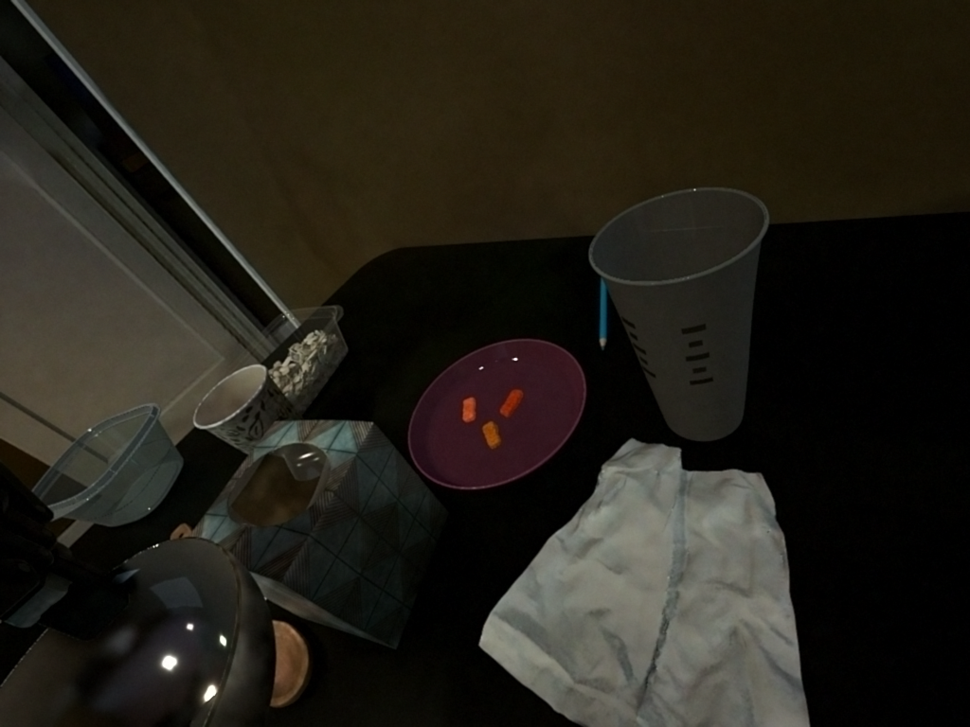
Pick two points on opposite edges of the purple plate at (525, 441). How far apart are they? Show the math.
True size ≈ 18.8 cm
Opposite edges: (412, 457), (583, 372)
Size in the image = √((583 - 412)² + (457 - 372)²) = 191 px
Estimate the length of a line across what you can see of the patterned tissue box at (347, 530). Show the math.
True size ≈ 16.8 cm
Opposite edges: (247, 457), (421, 584)
Size in the image = √((421 - 247)² + (584 - 457)²) = 215 px
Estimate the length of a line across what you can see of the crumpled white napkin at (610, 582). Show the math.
True size ≈ 16.8 cm
Opposite edges: (514, 582), (789, 582)
Size in the image = 789 - 514 = 275 px
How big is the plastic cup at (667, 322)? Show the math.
True size ≈ 14.9 cm
Opposite edges: (657, 401), (685, 189)
Size in the image = √((685 - 657)² + (401 - 189)²) = 214 px
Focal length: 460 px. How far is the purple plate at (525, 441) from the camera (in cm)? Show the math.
Depth = focal length · true size / size in the image = 460 · 18.8 / 191 = 45.3 cm
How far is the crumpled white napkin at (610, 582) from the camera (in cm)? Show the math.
Depth = focal length · true size / size in the image = 460 · 16.8 / 275 = 28.1 cm
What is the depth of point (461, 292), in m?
0.68
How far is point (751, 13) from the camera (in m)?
0.40
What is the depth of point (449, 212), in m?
0.78
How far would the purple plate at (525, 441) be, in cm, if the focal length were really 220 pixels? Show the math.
Depth = focal length · true size / size in the image = 220 · 18.8 / 191 = 21.7 cm
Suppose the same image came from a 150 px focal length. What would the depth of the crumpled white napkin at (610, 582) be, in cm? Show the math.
Depth = focal length · true size / size in the image = 150 · 16.8 / 275 = 9.2 cm
